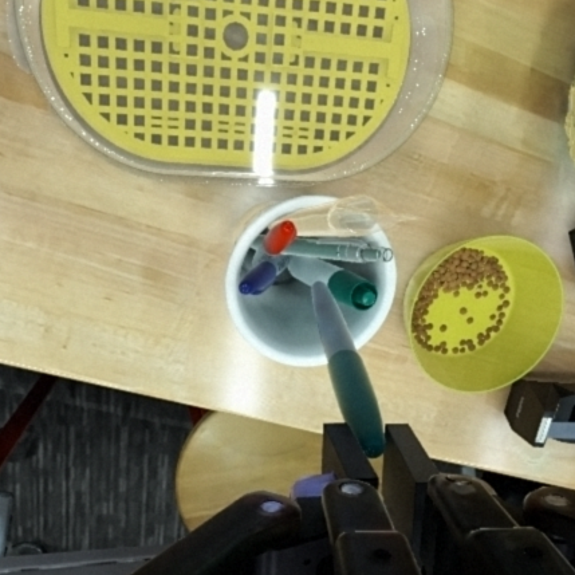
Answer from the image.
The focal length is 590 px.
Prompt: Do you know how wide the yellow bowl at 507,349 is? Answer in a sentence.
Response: I'd say 12.3cm.

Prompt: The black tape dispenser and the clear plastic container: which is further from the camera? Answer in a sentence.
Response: The more distant is the black tape dispenser.

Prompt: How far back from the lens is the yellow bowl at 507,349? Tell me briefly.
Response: Maybe 46.9cm.

